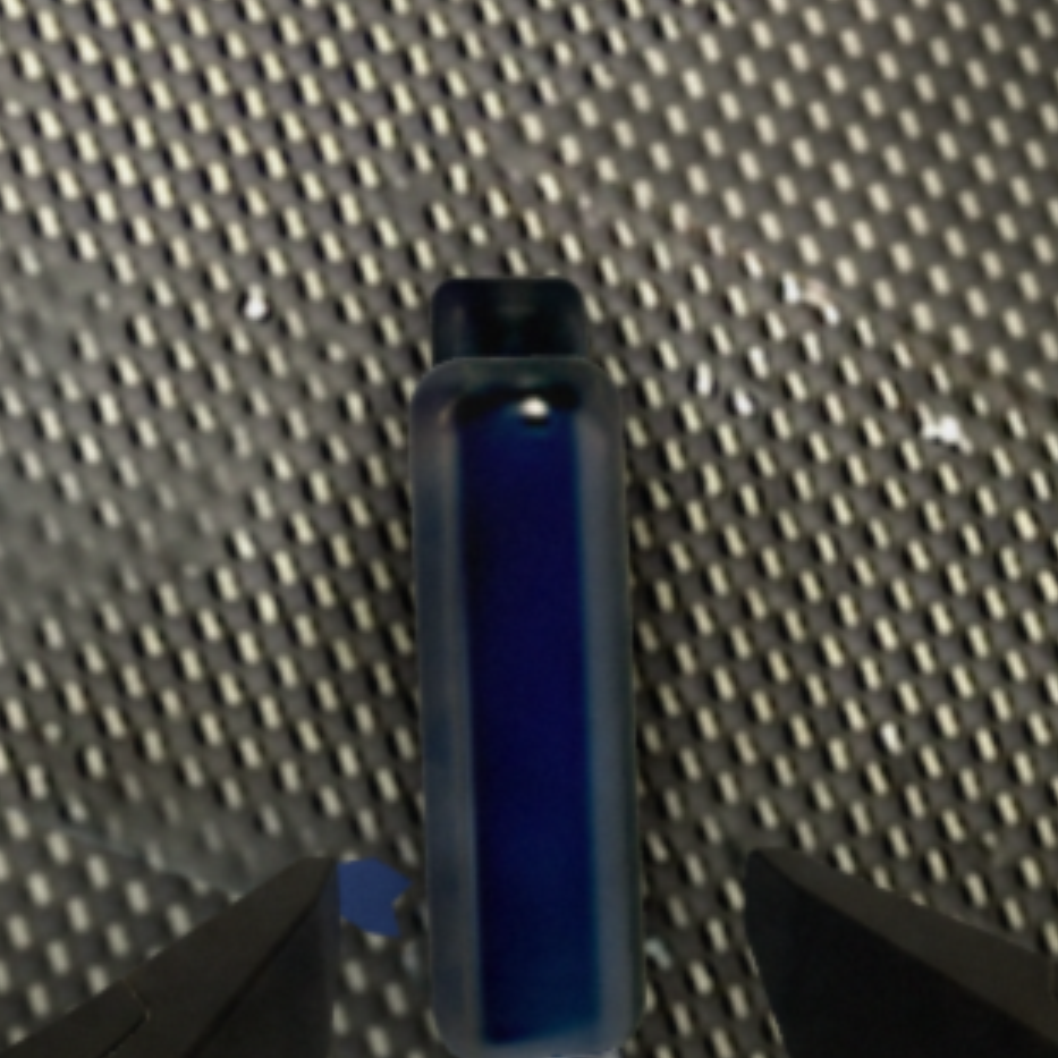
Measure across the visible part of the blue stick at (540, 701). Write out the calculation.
Actual size ≈ 2.8 cm
Edge pixels: (418, 707), (635, 698)
Size in the image = √((635 - 418)² + (707 - 698)²) = 217 px
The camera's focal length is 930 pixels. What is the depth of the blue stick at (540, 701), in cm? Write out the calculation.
Depth = focal length × actual size / size in the image = 930 × 2.8 / 217 = 12.0 cm
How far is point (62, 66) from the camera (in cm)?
13.7
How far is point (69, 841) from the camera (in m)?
0.129
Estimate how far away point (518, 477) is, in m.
0.119
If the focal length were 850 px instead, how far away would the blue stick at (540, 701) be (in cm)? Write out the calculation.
Depth = focal length × actual size / size in the image = 850 × 2.8 / 217 = 11.0 cm
